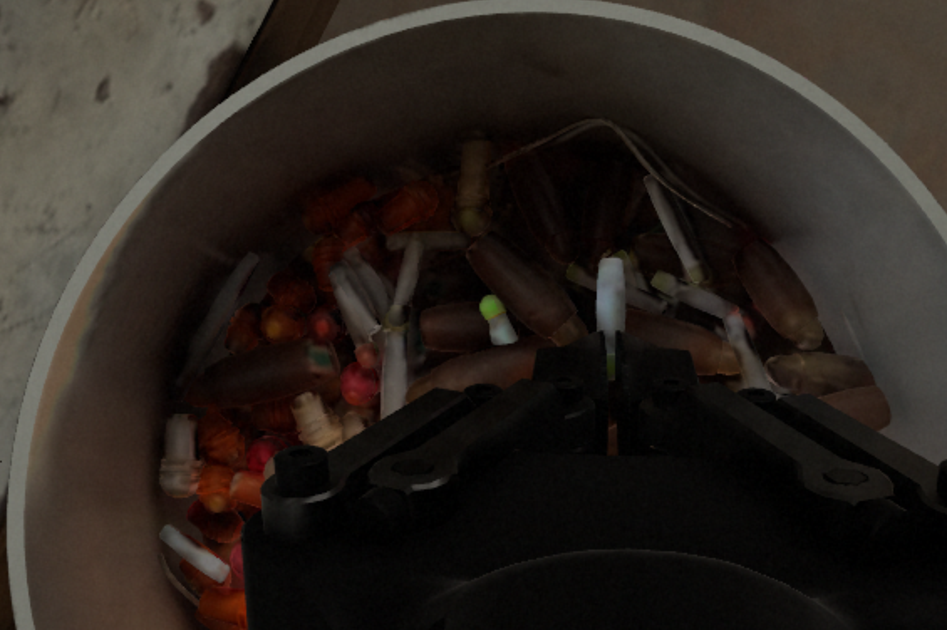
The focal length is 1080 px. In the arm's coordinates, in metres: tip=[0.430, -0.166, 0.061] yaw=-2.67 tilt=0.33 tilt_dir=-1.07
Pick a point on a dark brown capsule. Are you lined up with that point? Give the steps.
Dark brown capsule: at (552, 319)
Going straight down, the gripper lands at: (608, 342)
Error right in the image ≈ -0.012 m
Error up in the image ≈ 0.005 m
Image right, in the arm's axes = (cos(yaw), sin(yaw)) = (cos(-2.67), sin(-2.67)) = (-0.891, -0.454)
Image up, in the arm's axes = (-sin(yaw), cos(yaw)) = (0.454, -0.891)
Move = error right * image right + error up * image up = -0.012 * (-0.891, -0.454) + 0.005 * (0.454, -0.891) = (0.013, 0.001) m
New position = tip + move = (0.430, -0.166) + (0.013, 0.001) = (0.443, -0.165) m
Length of the move = sqrt(0.013^2 + 0.001^2) = 0.013 m
Lined up (within 0.02 m)? 0.013 < 0.02, so yes
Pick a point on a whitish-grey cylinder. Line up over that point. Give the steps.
Whitish-grey cylinder: at (388, 384)
Going straight down, the gripper lands at: (608, 342)
Error right in the image ≈ -0.052 m
Error up in the image ≈ -0.011 m
Image right, in the arm's axes = (cos(yaw), sin(yaw)) = (cos(-2.67), sin(-2.67)) = (-0.891, -0.454)
Image up, in the arm's axes = (-sin(yaw), cos(yaw)) = (0.454, -0.891)
Move = error right * image right + error up * image up = -0.052 * (-0.891, -0.454) + (-0.011) * (0.454, -0.891) = (0.041, 0.033) m
New position = tip + move = (0.430, -0.166) + (0.041, 0.033) = (0.471, -0.133) m
Length of the move = sqrt(0.041^2 + 0.033^2) = 0.053 m
Lined up before the move (within 0.02 m)? 0.053 >= 0.02, so no
